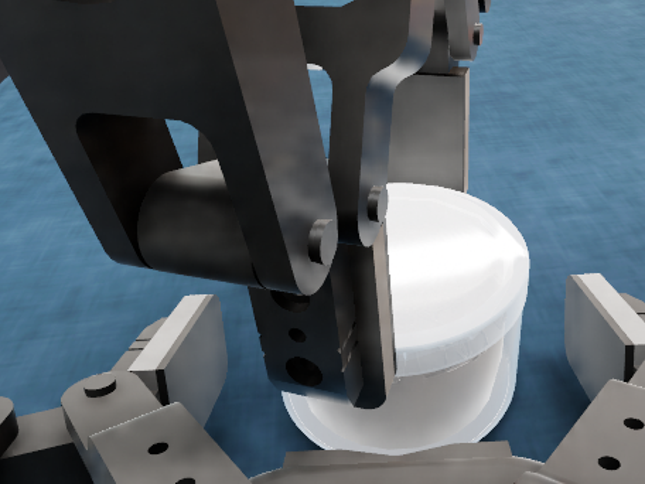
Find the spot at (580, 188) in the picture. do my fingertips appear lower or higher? Lower.
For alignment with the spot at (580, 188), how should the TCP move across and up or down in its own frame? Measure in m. 0.068 metres right and 0.012 metres up.
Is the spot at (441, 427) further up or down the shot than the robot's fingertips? Down.
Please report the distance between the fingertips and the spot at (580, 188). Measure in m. About 0.106 metres.
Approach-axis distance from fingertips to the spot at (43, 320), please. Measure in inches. About 1.0 inches.
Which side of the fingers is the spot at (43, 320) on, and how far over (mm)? 101 millimetres left.
